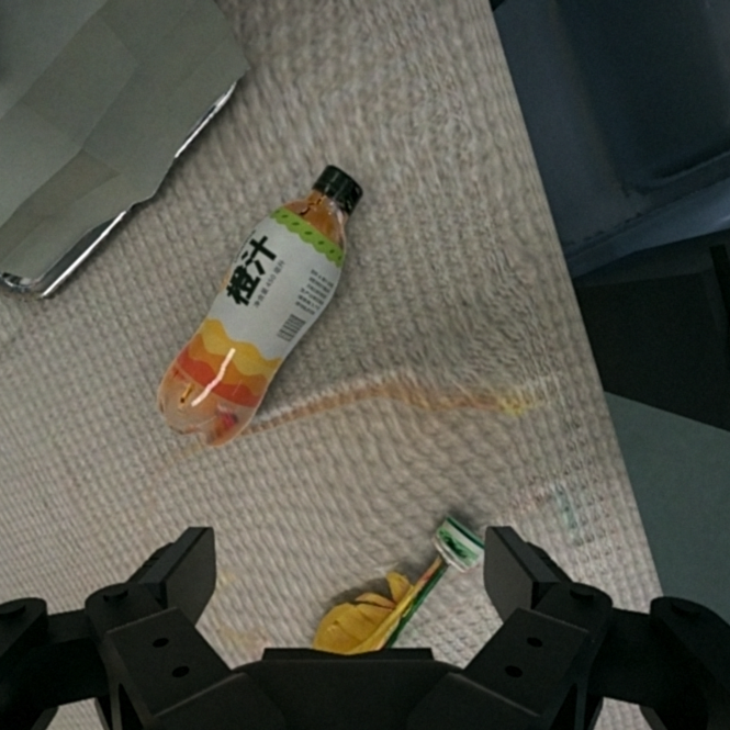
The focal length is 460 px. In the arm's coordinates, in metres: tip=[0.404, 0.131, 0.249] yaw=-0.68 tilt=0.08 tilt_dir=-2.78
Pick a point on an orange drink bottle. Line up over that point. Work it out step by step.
Orange drink bottle: at (255, 340)
Spot straight below the gripper: (361, 408)
Error right in the image ≈ -0.069 m
Error up in the image ≈ 0.057 m
Image right, in the arm's axes = (cos(yaw), sin(yaw)) = (cos(-0.68), sin(-0.68)) = (0.778, -0.629)
Image up, in the arm's axes = (-sin(yaw), cos(yaw)) = (0.629, 0.778)
Move = error right · image right + error up · image up = -0.069 · (0.778, -0.629) + 0.057 · (0.629, 0.778) = (-0.018, 0.088) m
Target = tip + move = (0.404, 0.131) + (-0.018, 0.088) = (0.386, 0.219) m
Distance to move = √((-0.018)² + 0.088²) = 0.090 m
Already lined up (within 0.02 m)? 0.090 ≥ 0.02, so no
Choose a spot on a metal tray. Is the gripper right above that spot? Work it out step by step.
Metal tray: at (29, 294)
Spot straight below the gripper: (361, 408)
Error right in the image ≈ -0.254 m
Error up in the image ≈ 0.089 m
Image right, in the arm's axes = (cos(yaw), sin(yaw)) = (cos(-0.68), sin(-0.68)) = (0.778, -0.629)
Image up, in the arm's axes = (-sin(yaw), cos(yaw)) = (0.629, 0.778)
Move = error right · image right + error up · image up = -0.254 · (0.778, -0.629) + 0.089 · (0.629, 0.778) = (-0.142, 0.229) m
Target = tip + move = (0.404, 0.131) + (-0.142, 0.229) = (0.262, 0.360) m
Distance to move = √((-0.142)² + 0.229²) = 0.269 m
Lined up (within 0.02 m)? 0.269 ≥ 0.02, so no
